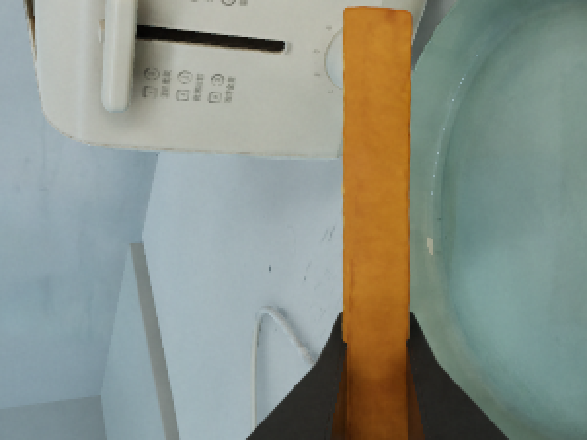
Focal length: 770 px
How much more remote from the camera is the spot at pixel (59, 361) than the spot at pixel (129, 37)? [centimetres] Digits only.
108.0

Need to know if the spot at pixel (12, 189) is further from the camera than the spot at pixel (289, 180).
Yes

How far is the white power cord at (252, 390) beyond the spot at pixel (443, 224) as seen from the camera? [centimetres] Digits only.
25.6

How far is it from the spot at pixel (12, 189) over to the spot at pixel (359, 154)? [centimetres] Digits only.
84.6

Quick one: depth of the spot at pixel (359, 154)? [centimetres] Digits only.
19.0

Can you estimate how far the white power cord at (252, 390) is from the spot at pixel (289, 180)? [centimetres] Digits only.
17.6

What depth would a depth sensor at the camera report for the spot at pixel (272, 146)? [centimetres] Digits only.
34.4

